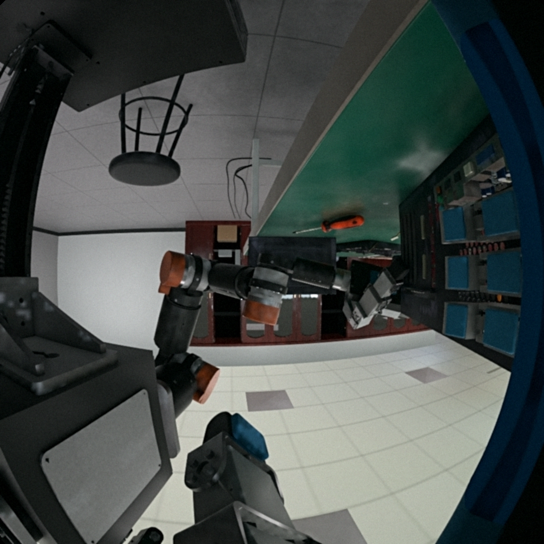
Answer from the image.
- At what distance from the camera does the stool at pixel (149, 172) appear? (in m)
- Approx. 0.928 meters.
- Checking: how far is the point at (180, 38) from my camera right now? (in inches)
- Approx. 15.3 inches.
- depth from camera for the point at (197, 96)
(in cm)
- Approx. 106.2 centimeters.
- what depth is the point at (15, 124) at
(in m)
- Approx. 0.279 meters.
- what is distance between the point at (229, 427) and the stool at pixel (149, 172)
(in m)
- Approx. 1.066 meters.
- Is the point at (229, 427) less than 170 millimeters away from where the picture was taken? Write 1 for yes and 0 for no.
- 1
